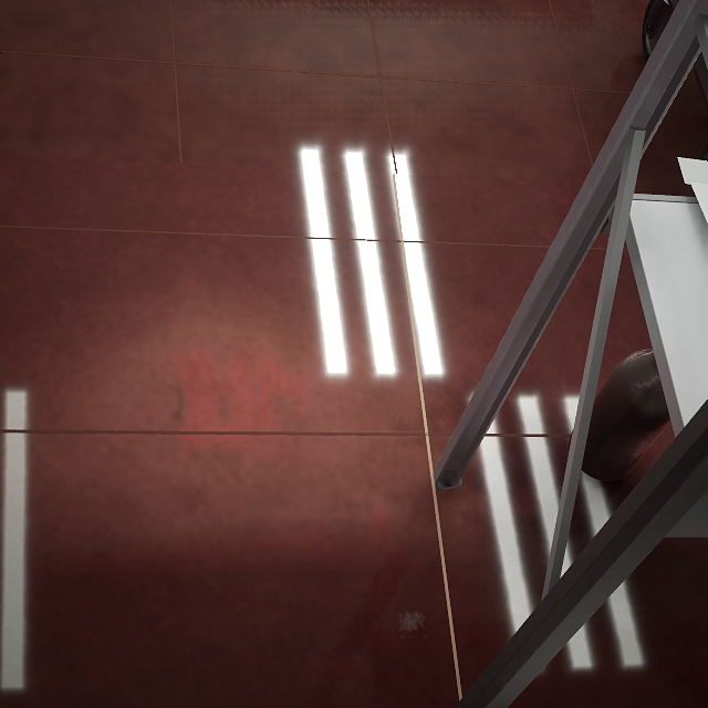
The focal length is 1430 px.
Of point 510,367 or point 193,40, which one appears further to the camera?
point 193,40

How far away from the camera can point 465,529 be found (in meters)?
2.28

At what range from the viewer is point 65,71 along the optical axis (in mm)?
2634

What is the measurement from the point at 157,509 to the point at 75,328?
35.3cm

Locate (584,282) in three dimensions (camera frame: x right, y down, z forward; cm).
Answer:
(42.4, -13.1, 261.8)

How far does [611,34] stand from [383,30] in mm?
504

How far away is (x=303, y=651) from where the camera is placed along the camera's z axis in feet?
6.93

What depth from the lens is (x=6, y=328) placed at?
90.83 inches

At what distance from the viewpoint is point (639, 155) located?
5.380ft

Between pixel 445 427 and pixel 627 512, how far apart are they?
83.9cm

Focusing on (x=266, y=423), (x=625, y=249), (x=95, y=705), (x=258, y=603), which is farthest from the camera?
(x=625, y=249)

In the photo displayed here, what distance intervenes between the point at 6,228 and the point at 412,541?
86.5 cm

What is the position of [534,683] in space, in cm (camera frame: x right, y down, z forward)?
(27.4, 49.9, 216.2)

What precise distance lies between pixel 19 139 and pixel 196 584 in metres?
0.90

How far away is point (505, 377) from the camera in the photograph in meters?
2.10

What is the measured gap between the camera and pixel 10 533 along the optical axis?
211.6 cm

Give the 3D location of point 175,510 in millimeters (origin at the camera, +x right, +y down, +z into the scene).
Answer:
(-275, 241, 2193)

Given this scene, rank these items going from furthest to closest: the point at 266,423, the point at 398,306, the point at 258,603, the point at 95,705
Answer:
the point at 398,306 > the point at 266,423 > the point at 258,603 > the point at 95,705

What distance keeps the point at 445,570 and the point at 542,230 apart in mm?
745

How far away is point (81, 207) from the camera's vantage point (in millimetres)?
2471

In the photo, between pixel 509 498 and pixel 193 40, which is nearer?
pixel 509 498

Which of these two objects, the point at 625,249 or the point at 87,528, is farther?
the point at 625,249

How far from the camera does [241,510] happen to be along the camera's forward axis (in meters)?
2.22
